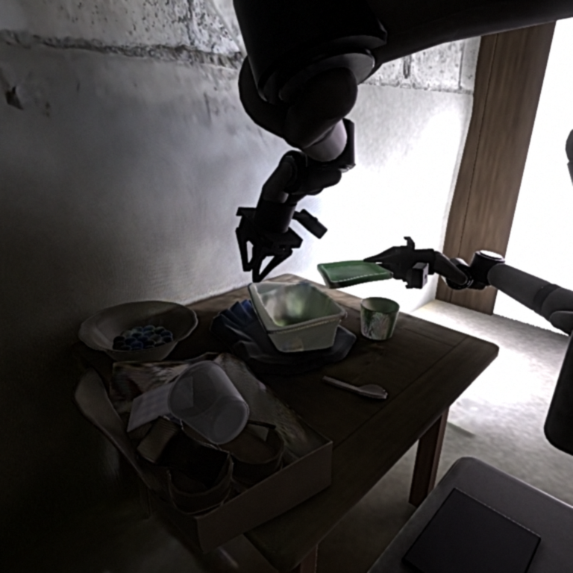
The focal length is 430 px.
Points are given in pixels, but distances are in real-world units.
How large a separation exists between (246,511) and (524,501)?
0.609 meters

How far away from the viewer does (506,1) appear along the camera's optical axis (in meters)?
0.249

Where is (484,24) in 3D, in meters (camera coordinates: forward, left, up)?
(0.262, -0.120, 0.159)

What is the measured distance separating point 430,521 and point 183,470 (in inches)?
19.10

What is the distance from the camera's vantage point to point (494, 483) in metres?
0.827

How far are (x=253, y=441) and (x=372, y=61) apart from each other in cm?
44.6

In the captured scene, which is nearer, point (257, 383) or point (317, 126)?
point (317, 126)

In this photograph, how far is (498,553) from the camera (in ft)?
2.243

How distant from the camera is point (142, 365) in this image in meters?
0.631

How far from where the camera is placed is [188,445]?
1.613ft

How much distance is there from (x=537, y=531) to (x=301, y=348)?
1.651 feet

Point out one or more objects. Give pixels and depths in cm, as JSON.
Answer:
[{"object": "spoon", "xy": [372, 389], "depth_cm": 70.1}, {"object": "rectangular container", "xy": [313, 324], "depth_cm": 77.0}, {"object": "small green pot", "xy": [376, 318], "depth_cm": 84.8}, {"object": "green lid", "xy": [357, 268], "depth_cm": 91.5}, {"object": "translucent white plastic cup", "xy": [205, 381], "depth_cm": 53.2}]

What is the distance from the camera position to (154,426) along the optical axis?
0.529m

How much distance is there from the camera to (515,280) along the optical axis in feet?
2.691

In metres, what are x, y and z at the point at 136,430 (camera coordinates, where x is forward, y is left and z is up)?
(0.603, 0.209, -0.201)

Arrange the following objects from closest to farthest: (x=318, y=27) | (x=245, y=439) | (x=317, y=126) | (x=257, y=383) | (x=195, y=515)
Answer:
1. (x=318, y=27)
2. (x=317, y=126)
3. (x=195, y=515)
4. (x=245, y=439)
5. (x=257, y=383)

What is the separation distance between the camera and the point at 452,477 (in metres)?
0.841

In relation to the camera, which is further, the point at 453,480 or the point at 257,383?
the point at 453,480
